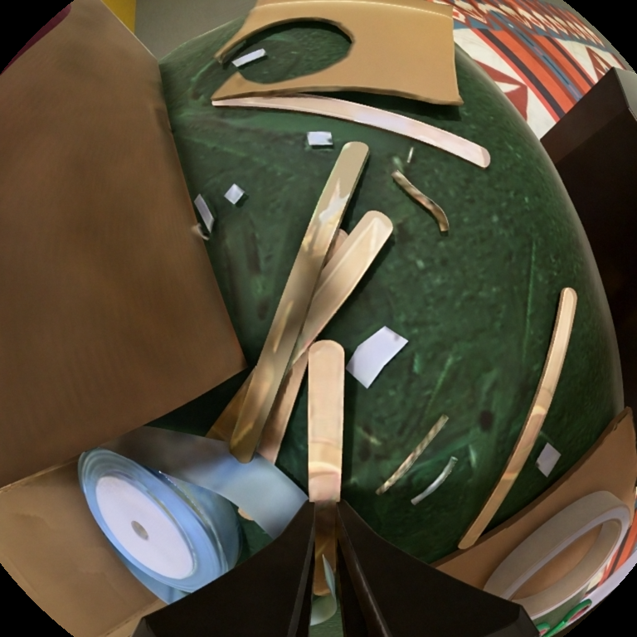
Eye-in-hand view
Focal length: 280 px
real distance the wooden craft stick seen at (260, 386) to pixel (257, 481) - 3.6 centimetres.
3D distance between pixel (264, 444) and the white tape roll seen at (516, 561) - 13.3 centimetres.
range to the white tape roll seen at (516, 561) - 6.9 centimetres.
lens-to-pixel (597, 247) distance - 22.9 centimetres.
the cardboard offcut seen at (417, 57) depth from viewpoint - 7.4 centimetres.
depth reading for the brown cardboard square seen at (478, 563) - 7.9 centimetres.
